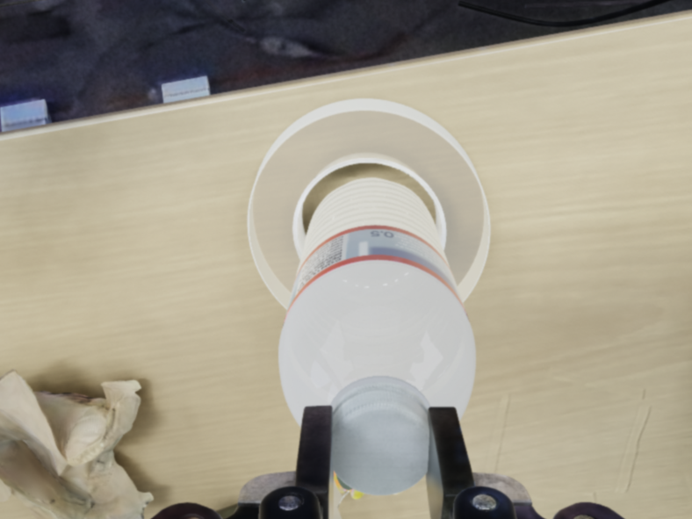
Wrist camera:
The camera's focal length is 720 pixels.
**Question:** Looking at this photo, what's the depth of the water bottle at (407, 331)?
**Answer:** 20.0 centimetres

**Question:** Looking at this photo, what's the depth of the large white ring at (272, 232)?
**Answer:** 38.1 centimetres

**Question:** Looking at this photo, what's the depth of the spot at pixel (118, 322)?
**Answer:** 43.2 centimetres

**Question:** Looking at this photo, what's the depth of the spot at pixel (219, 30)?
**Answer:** 116.8 centimetres

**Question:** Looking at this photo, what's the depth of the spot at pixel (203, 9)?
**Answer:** 115.8 centimetres

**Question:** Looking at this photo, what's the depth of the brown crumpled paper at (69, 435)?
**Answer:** 40.5 centimetres

